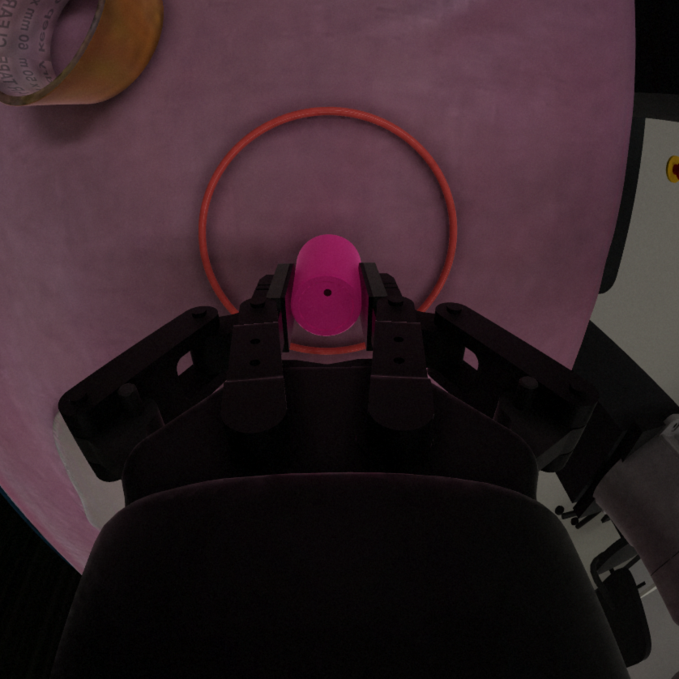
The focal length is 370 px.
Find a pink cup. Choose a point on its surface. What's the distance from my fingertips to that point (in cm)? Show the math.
Where the fingertips would meet: at (326, 289), depth ~ 15.6 cm
Pink cup: at (324, 299), depth ~ 14.0 cm
Forward = object depth - fingertip depth = 14.0 - 15.6 = -1.6 cm
Right of the fingertips ~ 0.0 cm
Down from the fingertips ~ 0.4 cm
Straight-line distance = sqrt(forward**2 + right**2 + down**2) = sqrt((-1.6)**2 + 0.0**2 + 0.4**2) = 1.6 cm
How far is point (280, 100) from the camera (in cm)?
16.9
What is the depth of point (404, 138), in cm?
17.8
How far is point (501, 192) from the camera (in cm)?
19.7
